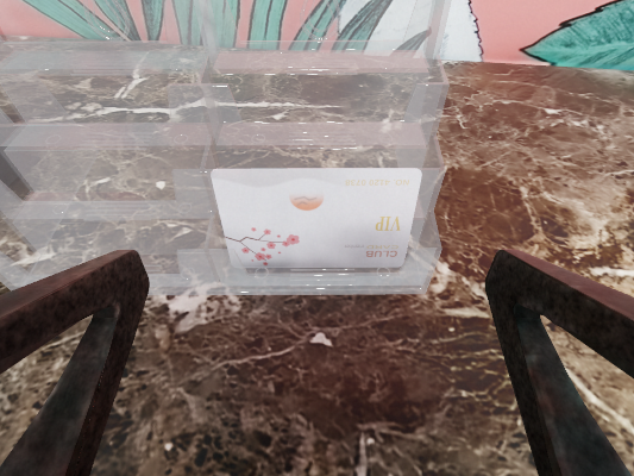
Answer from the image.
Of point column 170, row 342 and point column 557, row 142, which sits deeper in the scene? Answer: point column 557, row 142
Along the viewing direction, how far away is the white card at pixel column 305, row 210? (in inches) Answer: about 5.7 inches
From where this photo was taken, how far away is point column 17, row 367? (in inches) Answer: about 5.7 inches
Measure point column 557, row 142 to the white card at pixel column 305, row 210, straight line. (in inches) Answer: about 7.6 inches
